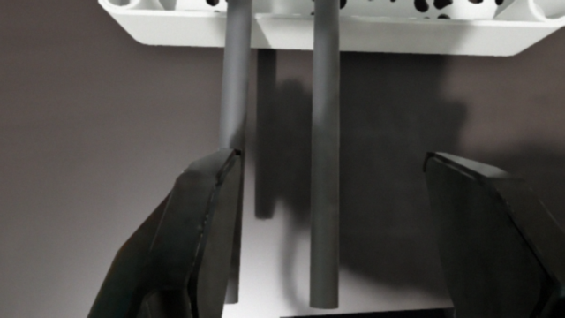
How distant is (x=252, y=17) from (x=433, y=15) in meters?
0.085

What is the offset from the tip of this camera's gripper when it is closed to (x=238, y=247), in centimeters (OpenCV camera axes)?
(-2.8, 2.8, 2.3)

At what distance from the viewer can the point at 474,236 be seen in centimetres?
7.9

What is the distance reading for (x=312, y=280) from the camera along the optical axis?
13.0 centimetres

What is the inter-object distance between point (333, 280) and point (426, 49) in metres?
0.110

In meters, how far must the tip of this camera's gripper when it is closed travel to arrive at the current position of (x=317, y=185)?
0.027

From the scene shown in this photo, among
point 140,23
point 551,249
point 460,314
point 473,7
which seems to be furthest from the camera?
point 473,7

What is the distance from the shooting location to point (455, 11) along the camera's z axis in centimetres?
18.6

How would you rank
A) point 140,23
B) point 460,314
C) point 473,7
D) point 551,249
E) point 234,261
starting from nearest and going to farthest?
point 551,249 → point 460,314 → point 234,261 → point 140,23 → point 473,7

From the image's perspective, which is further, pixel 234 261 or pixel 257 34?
pixel 257 34

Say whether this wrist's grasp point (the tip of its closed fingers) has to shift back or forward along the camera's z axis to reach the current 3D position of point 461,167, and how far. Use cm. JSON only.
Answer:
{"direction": "back", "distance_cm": 2.1}

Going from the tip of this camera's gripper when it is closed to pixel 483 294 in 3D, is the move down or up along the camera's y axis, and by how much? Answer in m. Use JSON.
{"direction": "down", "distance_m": 0.024}

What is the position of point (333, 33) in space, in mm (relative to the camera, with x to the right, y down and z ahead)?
(17, -43, 144)

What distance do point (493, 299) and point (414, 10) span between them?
148mm

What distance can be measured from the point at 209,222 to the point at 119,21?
0.416ft

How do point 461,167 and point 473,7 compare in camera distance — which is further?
point 473,7

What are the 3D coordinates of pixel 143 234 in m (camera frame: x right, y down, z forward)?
(-0.025, 0.013, 0.074)

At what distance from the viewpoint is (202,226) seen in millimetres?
67

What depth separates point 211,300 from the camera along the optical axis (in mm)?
72

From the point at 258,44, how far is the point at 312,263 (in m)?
0.099

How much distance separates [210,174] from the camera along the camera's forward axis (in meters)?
0.080

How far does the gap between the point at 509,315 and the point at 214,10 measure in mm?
166

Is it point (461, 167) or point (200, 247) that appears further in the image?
point (461, 167)

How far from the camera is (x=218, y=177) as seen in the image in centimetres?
8.0

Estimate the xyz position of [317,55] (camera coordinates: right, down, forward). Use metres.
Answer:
(0.012, -0.035, 0.143)

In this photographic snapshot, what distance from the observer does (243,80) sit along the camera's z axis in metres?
0.141

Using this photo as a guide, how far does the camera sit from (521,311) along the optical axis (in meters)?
0.063
